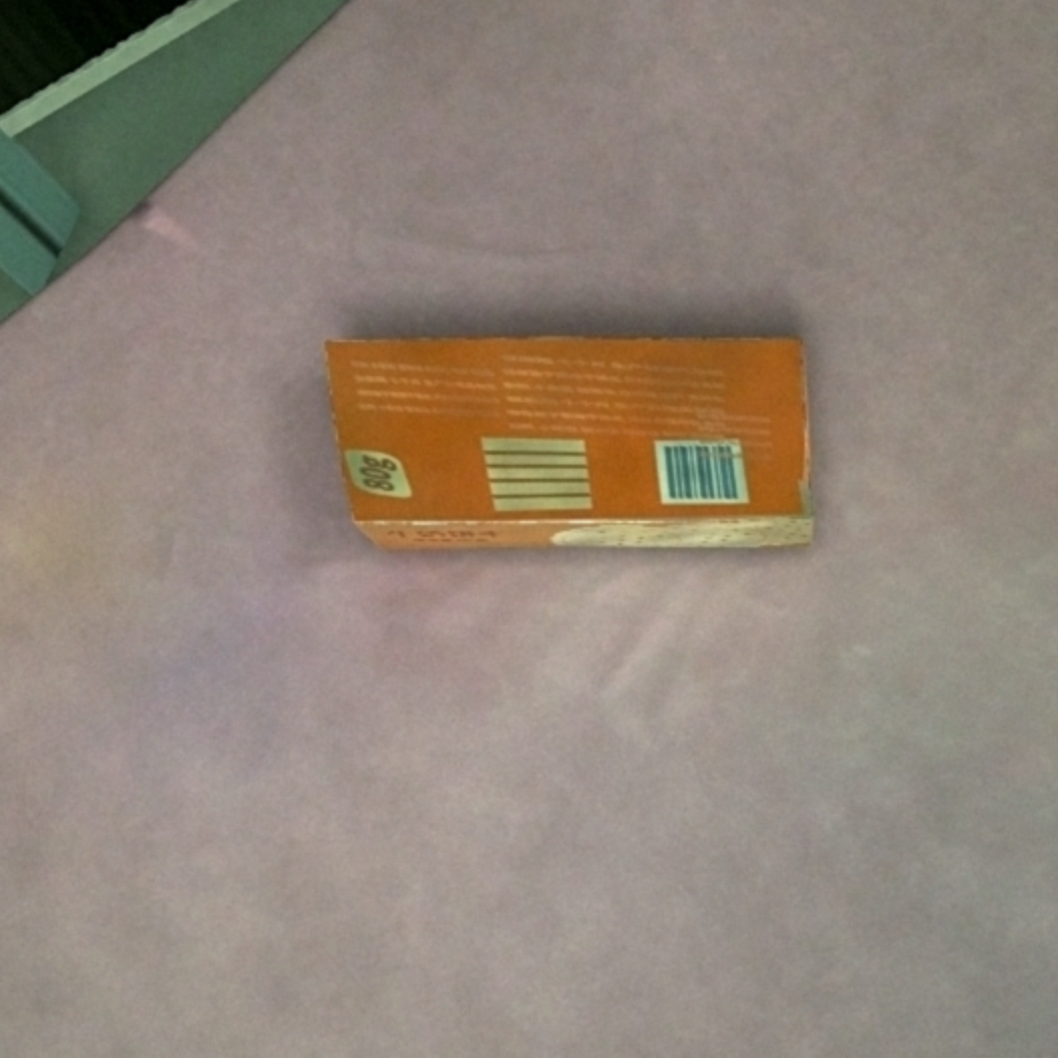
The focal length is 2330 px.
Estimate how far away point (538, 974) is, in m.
1.03
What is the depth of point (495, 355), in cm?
104.8
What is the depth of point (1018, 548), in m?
1.04
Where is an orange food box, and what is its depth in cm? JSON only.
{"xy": [654, 427], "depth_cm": 102.9}
